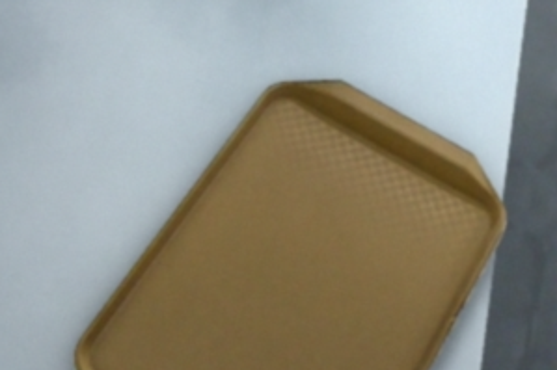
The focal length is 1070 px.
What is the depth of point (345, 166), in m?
1.197
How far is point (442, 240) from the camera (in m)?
1.168
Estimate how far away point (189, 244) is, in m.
1.124
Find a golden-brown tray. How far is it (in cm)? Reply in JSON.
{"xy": [241, 285], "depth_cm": 110.9}
